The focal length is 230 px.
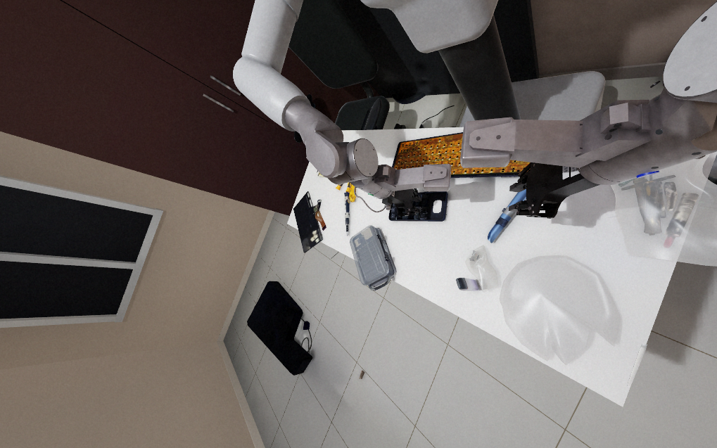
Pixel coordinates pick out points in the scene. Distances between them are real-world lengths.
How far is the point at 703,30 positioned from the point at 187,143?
1.638 metres

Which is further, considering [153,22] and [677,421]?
[153,22]

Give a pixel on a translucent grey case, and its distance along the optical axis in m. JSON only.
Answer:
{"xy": [374, 264], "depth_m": 0.649}

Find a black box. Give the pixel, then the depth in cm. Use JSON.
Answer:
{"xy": [276, 329], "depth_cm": 202.9}

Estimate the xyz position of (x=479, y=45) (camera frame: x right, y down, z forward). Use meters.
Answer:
(0.285, -0.419, 0.547)

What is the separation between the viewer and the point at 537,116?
931 millimetres

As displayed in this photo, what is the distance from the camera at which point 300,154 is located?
66.91 inches

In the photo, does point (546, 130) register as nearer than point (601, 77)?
Yes

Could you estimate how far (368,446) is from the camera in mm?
1345

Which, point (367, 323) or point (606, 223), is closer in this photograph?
point (606, 223)

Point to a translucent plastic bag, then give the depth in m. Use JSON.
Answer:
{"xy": [533, 293], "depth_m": 0.417}

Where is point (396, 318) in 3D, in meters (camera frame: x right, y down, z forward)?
(0.232, 0.574, 1.413)

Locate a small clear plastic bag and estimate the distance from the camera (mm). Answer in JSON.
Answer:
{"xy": [490, 278], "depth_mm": 478}

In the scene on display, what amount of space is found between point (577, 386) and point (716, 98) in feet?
3.858

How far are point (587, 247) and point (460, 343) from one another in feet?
3.071

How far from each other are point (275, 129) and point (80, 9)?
846 millimetres

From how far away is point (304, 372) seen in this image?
5.943ft

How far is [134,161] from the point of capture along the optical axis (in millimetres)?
1173

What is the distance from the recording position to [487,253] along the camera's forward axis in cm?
51.3

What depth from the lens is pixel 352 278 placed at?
1.709 metres

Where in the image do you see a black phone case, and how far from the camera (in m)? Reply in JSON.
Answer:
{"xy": [440, 216], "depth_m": 0.600}

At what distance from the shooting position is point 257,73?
18.68 inches
